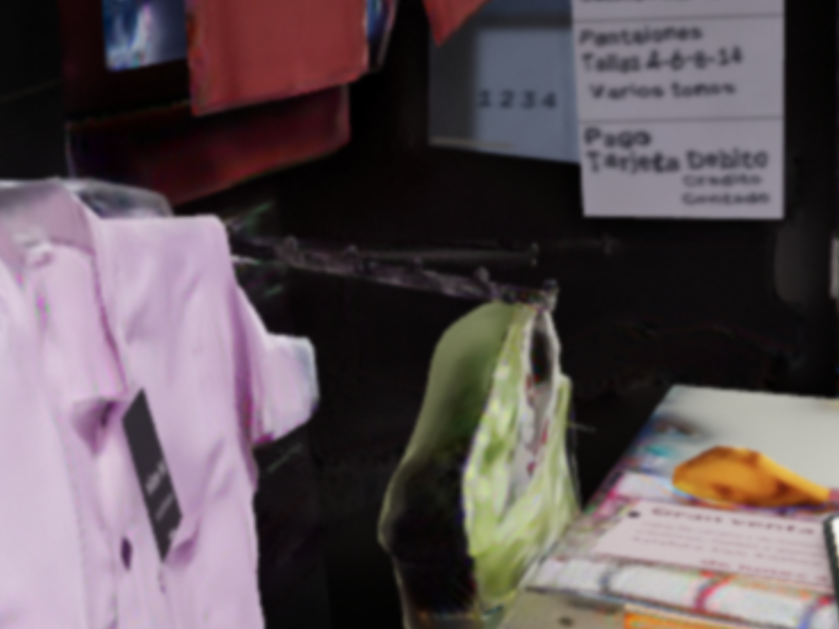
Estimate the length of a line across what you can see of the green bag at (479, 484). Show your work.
Real size ≈ 13.1 cm
Endpoints: (403, 458), (576, 517)
Size in pixels = sqrt((576 - 403)^2 + (517 - 458)^2) = 183 px
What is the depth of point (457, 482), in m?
1.02
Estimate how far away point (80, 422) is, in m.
0.81
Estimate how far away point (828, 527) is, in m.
1.04
